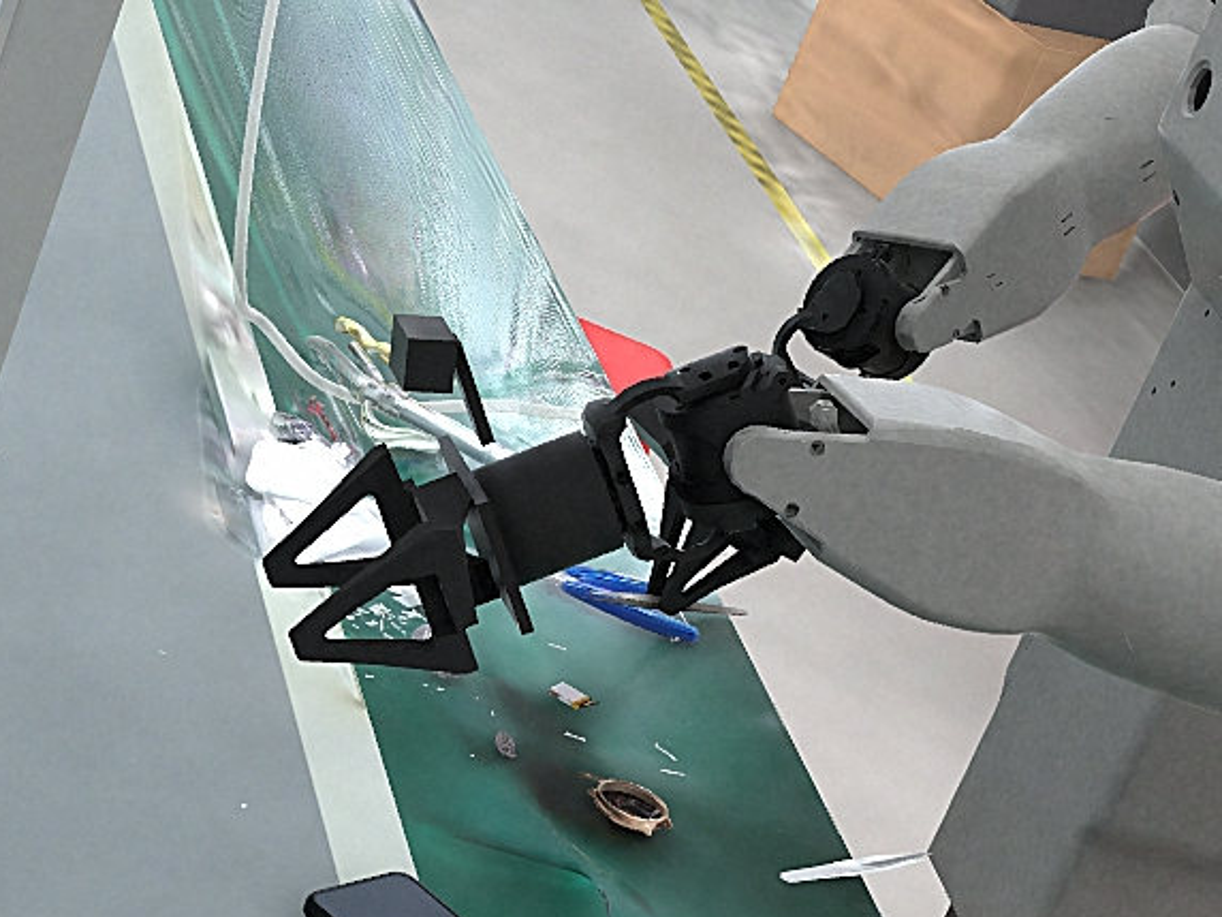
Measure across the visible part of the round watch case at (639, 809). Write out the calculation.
Physical size ≈ 4.9 cm
Edges: (596, 788), (672, 826)
Size in the image = √((672 - 596)² + (826 - 788)²) = 85 px
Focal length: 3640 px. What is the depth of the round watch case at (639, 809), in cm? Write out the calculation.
Distance from the camera = focal length · physical size / size in the image = 3640 · 4.9 / 85 = 209.8 cm
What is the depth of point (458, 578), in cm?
157.3
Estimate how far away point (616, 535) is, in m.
1.626
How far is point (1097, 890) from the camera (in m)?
2.040
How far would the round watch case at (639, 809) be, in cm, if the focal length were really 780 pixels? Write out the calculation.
Distance from the camera = focal length · physical size / size in the image = 780 · 4.9 / 85 = 45.0 cm
